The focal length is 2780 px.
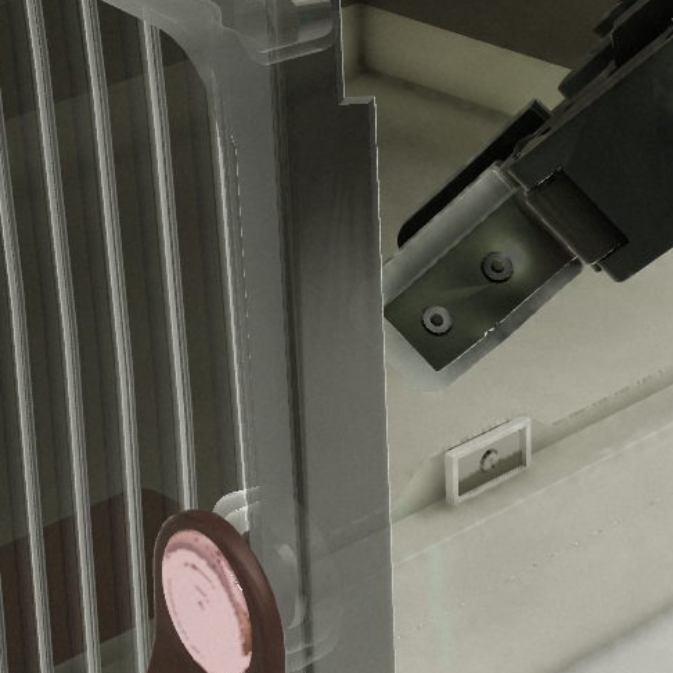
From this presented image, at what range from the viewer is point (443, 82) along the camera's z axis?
881 mm

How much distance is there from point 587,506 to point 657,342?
145 mm

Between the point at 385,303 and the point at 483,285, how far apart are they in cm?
1.8

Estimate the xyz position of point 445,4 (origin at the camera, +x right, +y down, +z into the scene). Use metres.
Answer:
(0.034, -0.104, 0.869)

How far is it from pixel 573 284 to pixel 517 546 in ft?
0.64

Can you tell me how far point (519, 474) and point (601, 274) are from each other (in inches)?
7.54

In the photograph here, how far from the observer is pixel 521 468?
0.57 meters

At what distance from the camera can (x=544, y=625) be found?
0.58 meters

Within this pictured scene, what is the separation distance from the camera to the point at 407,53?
2.917 ft

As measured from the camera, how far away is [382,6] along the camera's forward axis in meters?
0.89

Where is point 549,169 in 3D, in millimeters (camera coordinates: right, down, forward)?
(31, -25, 410)

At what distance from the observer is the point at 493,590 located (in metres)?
0.57

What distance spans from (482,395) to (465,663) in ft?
0.46

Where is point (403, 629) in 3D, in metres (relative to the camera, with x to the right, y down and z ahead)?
(0.013, 0.058, 0.550)

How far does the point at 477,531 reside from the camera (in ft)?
1.83

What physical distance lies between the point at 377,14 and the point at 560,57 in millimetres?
81

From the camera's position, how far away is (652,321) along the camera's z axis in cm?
72.9

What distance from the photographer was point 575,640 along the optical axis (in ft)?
1.94
